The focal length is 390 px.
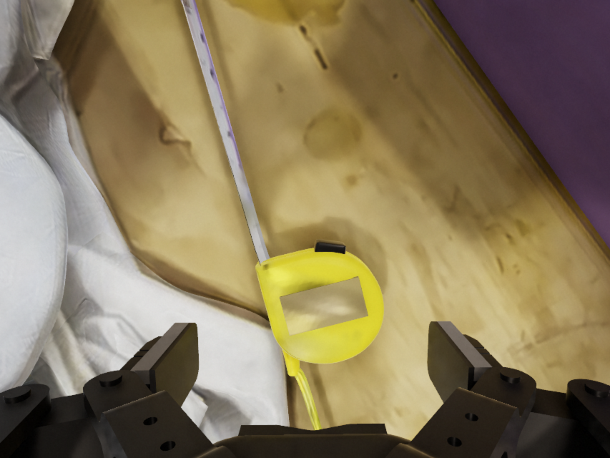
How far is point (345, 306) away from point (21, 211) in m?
0.134

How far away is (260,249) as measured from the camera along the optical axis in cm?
20.5

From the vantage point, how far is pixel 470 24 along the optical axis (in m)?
0.181

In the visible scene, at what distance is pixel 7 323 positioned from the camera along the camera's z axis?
11.0 cm

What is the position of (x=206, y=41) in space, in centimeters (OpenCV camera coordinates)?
(-4.8, -9.2, 19.3)

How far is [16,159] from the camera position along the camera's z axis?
0.140m

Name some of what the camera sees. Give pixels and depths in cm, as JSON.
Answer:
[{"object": "yellow tape measure", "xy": [310, 312], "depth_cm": 18.9}]

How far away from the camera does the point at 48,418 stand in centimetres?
9.3

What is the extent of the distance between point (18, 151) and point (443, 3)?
195 mm

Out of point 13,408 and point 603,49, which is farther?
point 603,49

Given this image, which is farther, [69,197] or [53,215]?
[69,197]

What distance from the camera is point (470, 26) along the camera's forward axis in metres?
0.182

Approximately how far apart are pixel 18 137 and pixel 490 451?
0.568ft

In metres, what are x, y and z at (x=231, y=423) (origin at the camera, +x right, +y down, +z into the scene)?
(-0.041, 0.108, 0.217)

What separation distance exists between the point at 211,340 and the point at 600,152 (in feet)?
0.659

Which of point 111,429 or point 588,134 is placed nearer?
point 111,429

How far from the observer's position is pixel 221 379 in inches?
7.84

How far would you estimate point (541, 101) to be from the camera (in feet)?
0.571
